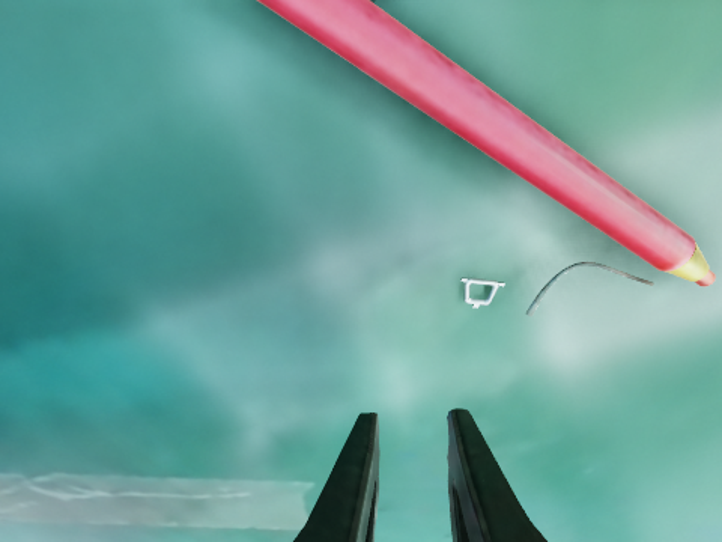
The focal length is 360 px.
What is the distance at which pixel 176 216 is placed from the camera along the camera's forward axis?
0.332 ft

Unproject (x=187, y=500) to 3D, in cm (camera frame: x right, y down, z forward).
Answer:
(-7.6, 10.3, 17.5)

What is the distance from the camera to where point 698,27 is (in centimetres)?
6.5

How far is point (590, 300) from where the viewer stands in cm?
10.0

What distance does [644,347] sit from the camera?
106mm

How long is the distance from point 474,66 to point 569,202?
1.43 inches

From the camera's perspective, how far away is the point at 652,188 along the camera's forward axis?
0.082 metres

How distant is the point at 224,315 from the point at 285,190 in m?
0.046

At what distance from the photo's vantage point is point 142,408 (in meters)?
0.143

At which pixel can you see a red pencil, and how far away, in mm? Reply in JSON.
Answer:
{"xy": [510, 146], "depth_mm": 72}

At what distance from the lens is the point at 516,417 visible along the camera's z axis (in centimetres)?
12.8

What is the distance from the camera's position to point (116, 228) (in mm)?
105

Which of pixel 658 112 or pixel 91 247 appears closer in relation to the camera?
pixel 658 112

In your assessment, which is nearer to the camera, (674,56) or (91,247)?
(674,56)

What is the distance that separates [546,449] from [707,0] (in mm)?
145

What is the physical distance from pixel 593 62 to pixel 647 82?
13 millimetres

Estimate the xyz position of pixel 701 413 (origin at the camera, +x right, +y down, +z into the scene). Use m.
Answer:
(0.126, 0.053, 0.118)

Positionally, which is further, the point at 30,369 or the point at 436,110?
the point at 30,369
